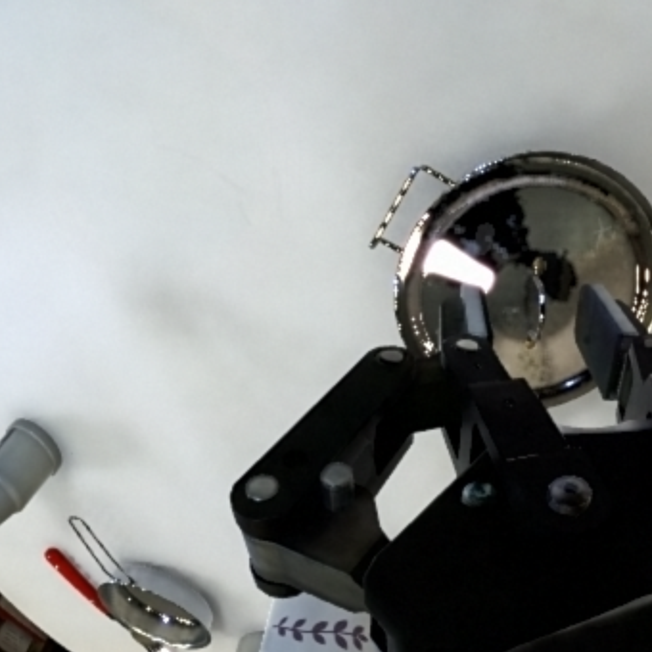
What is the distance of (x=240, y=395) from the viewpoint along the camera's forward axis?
10.56 inches

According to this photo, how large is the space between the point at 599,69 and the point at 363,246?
0.122 metres

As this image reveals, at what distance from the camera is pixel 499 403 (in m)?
0.092

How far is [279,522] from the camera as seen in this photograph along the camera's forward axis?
8.0cm

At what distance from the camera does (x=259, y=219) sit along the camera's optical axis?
8.68 inches

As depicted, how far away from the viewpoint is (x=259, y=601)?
14.49 inches

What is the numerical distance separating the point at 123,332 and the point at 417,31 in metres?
0.204

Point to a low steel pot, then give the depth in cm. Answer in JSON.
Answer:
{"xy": [589, 163], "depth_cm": 14.8}

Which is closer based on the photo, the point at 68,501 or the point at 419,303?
the point at 419,303

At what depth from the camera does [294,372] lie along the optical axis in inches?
10.04

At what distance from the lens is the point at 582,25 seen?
157mm

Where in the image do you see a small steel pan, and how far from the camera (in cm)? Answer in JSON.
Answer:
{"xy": [162, 622], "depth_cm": 41.0}

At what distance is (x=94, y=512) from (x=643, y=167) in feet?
1.342

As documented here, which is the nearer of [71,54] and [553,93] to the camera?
[553,93]

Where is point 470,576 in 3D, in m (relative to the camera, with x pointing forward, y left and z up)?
(0.067, -0.019, -0.036)

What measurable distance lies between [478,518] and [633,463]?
0.032 m

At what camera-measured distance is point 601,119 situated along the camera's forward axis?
0.173 m

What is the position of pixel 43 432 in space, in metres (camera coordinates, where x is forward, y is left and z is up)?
(0.317, 0.193, -0.077)

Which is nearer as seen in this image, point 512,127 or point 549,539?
point 549,539
